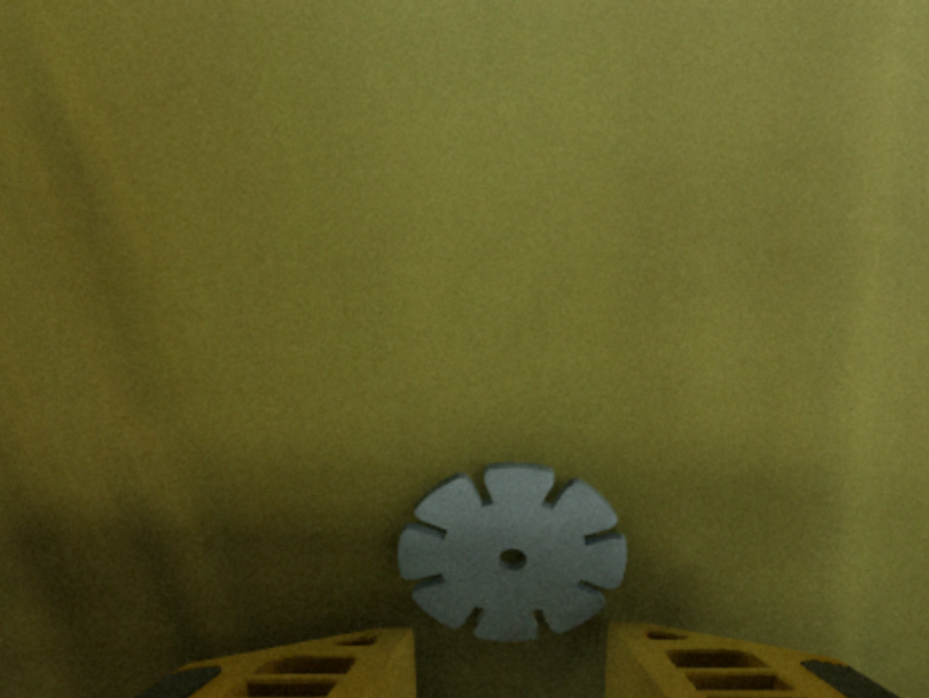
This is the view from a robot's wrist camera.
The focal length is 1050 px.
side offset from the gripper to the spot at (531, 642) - 0.3 cm right.
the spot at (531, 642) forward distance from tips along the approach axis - 0.5 cm.
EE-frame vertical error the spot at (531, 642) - 0.1 cm up.
